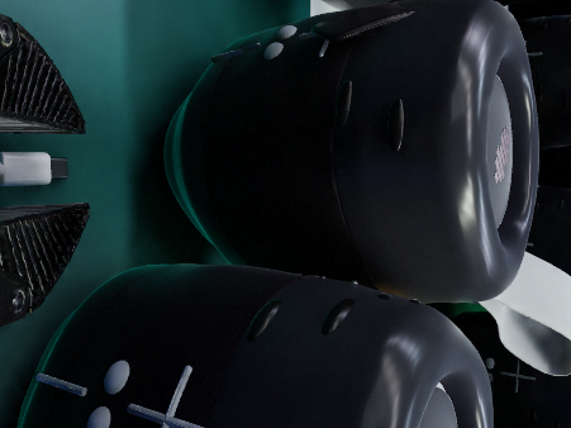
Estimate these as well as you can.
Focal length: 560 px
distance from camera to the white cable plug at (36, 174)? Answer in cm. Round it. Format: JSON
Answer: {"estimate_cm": 20}
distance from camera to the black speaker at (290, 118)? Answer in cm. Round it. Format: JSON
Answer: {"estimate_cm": 19}
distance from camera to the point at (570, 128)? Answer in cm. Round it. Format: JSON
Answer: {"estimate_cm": 48}
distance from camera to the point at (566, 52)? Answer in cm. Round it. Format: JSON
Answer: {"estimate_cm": 46}
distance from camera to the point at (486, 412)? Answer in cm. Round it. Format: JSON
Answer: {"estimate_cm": 19}
